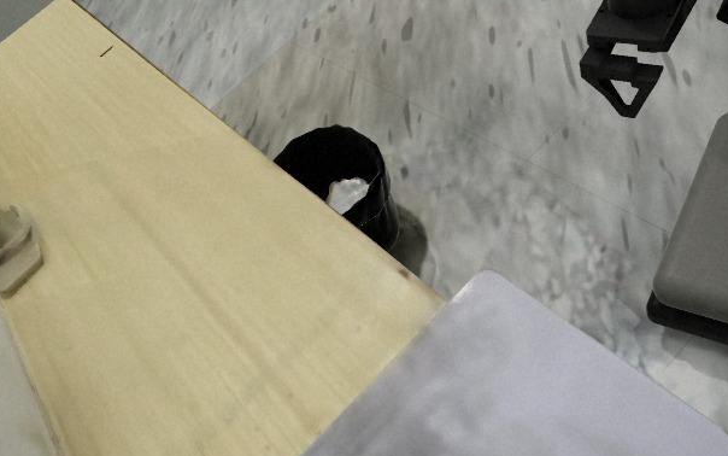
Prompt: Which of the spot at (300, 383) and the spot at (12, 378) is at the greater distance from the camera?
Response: spot at (12, 378)

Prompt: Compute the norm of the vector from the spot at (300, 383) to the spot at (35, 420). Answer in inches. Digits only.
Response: 13.8

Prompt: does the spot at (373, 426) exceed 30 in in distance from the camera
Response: No

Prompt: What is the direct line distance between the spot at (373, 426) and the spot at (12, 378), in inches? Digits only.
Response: 19.9

